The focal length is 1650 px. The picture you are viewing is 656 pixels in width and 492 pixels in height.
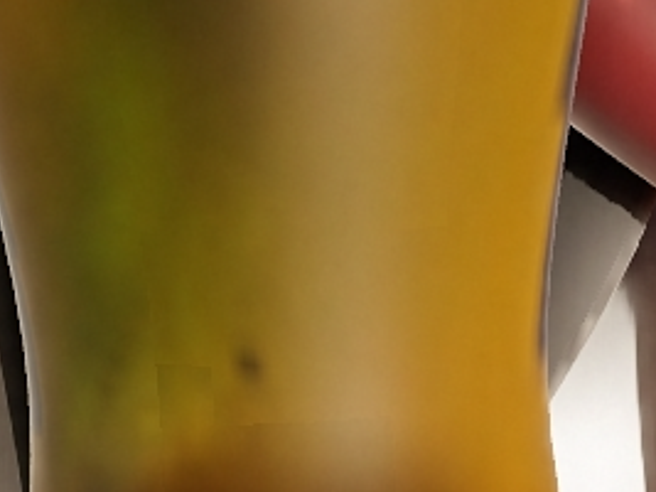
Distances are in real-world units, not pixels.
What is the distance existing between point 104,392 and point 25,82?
12 millimetres

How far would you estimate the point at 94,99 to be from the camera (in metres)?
0.057

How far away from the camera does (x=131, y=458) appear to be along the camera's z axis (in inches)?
2.36

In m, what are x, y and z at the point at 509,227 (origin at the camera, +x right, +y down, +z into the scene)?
(0.007, -0.001, 0.061)

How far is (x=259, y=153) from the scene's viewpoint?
2.21 inches

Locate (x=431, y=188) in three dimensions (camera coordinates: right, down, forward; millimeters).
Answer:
(4, -2, 58)

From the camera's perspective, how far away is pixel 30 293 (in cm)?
6.3

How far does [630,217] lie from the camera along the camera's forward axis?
94 mm

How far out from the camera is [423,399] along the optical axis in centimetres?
6.0

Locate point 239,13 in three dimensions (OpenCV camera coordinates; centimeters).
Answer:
(-0.3, -0.8, 5.5)

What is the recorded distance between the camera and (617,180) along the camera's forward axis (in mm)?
94

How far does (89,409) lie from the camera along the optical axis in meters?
0.061

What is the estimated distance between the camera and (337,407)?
5.8cm
